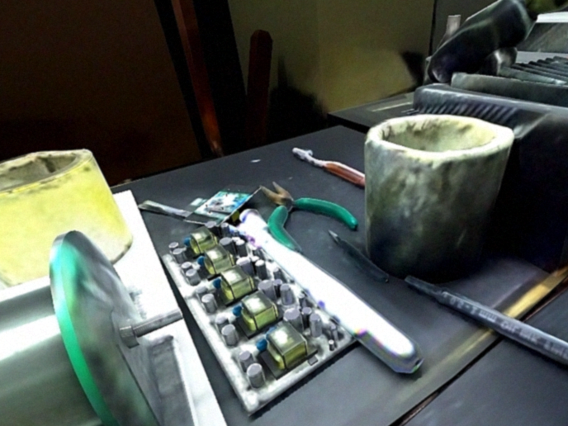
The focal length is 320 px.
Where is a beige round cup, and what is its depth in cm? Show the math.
Position in the image: (434, 208)
Opposite edges: (364, 187), (494, 206)
Size in pixels = √((494 - 364)² + (206 - 187)²) = 131 px
Real size ≈ 8.4 cm
Depth = focal length · real size / size in pixels = 320 · 8.4 / 131 = 20.5 cm
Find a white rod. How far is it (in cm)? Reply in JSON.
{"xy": [355, 320], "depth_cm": 18.7}
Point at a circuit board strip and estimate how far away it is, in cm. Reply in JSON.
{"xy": [227, 305], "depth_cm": 21.4}
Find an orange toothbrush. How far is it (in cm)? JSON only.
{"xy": [351, 177], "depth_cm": 35.7}
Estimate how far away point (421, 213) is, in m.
0.194
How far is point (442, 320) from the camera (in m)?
0.200
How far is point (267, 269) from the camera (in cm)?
24.5
